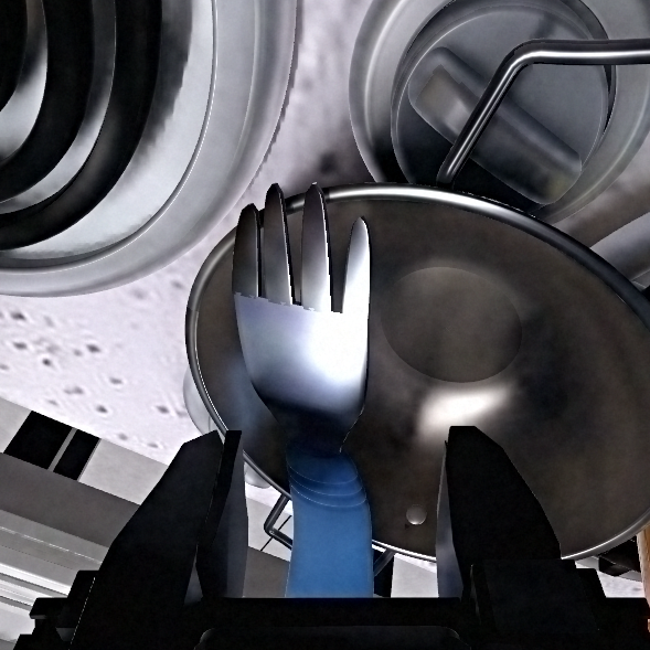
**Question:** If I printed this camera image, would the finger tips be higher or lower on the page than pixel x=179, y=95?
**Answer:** lower

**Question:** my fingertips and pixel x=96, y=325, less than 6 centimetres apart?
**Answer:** no

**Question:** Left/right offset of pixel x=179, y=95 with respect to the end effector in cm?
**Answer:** 2.9 centimetres to the left

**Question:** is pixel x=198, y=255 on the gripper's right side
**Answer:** no

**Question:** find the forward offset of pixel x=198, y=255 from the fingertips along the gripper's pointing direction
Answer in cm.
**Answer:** 3.7 centimetres

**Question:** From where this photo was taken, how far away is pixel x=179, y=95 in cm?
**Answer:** 11.5 centimetres

